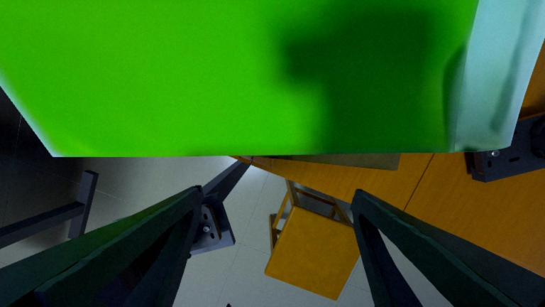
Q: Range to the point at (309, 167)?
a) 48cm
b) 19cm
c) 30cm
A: c)
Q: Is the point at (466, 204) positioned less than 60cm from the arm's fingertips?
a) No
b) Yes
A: b)
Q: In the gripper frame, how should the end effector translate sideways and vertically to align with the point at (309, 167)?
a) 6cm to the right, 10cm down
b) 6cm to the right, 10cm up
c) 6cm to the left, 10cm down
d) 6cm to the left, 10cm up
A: a)
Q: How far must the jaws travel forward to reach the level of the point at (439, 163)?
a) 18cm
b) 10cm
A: a)
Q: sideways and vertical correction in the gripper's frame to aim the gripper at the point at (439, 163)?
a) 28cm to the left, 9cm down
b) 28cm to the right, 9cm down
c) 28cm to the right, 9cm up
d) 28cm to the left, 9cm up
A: b)
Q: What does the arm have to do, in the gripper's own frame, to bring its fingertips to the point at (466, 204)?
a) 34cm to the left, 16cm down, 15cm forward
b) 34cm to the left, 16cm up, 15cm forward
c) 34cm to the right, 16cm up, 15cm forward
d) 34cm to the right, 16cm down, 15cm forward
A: d)
